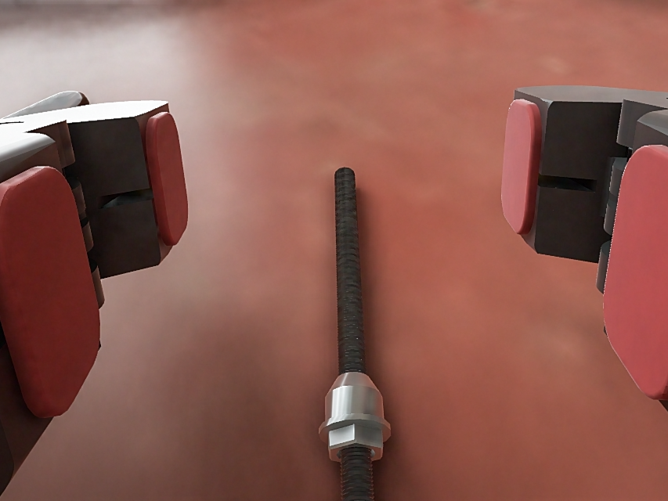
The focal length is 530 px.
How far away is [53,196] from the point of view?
80 mm

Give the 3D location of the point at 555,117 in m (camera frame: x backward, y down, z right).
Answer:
(-0.123, -0.031, 0.051)

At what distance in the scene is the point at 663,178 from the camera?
7.2 centimetres

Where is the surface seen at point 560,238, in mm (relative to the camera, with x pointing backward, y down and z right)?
(-131, -3, 56)

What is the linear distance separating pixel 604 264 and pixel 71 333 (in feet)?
0.34

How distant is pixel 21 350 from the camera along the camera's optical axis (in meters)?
0.07

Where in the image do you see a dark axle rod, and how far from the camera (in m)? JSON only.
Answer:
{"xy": [360, 414], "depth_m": 0.140}

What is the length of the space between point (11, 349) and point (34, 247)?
14mm

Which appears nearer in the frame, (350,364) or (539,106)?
(539,106)

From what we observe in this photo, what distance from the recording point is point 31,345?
0.228ft

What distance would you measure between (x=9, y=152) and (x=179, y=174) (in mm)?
80

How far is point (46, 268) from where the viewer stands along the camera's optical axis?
7.6cm

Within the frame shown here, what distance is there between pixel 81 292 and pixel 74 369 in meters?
0.01

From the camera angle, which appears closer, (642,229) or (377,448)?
(642,229)

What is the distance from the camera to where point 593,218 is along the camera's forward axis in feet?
0.41

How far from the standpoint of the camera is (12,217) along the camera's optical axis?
0.220ft

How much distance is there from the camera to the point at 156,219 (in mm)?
136
